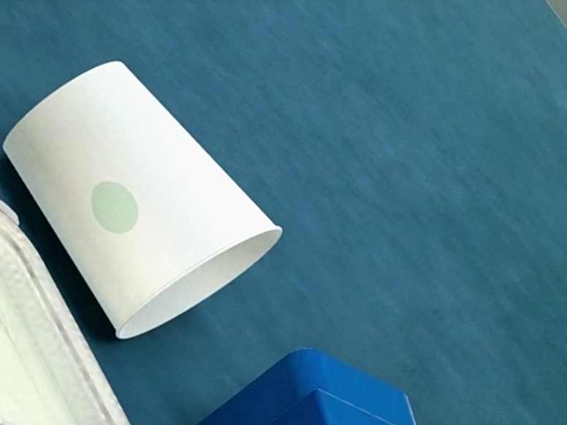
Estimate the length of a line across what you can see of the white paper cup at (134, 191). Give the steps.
Actual span ≈ 5.9 cm
Edges: (59, 238), (203, 149)
Apparent span = √((203 − 59)² + (238 − 149)²) = 169 px
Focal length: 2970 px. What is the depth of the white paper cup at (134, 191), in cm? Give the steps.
Distance from the camera = focal length × actual span / apparent span = 2970 × 5.9 / 169 = 103.7 cm
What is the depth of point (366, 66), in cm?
134.2
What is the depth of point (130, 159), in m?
1.016
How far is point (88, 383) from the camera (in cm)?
99.3
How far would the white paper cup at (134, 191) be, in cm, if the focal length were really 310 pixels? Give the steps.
Distance from the camera = focal length × actual span / apparent span = 310 × 5.9 / 169 = 10.8 cm
